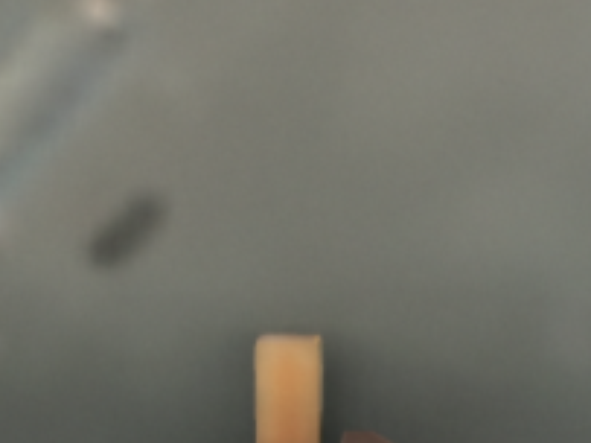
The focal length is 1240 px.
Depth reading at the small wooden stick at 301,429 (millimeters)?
Estimated at 107 millimetres.

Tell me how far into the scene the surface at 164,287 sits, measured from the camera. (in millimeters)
It's 110 millimetres away.

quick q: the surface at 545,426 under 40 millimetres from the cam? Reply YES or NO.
NO.

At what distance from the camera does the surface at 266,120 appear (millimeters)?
108 millimetres.

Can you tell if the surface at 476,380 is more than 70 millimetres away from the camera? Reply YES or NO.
YES.

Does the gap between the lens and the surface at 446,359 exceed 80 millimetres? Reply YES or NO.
YES.

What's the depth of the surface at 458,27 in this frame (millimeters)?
The surface at 458,27 sits about 106 millimetres away.

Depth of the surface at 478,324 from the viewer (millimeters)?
I'd say 109 millimetres.

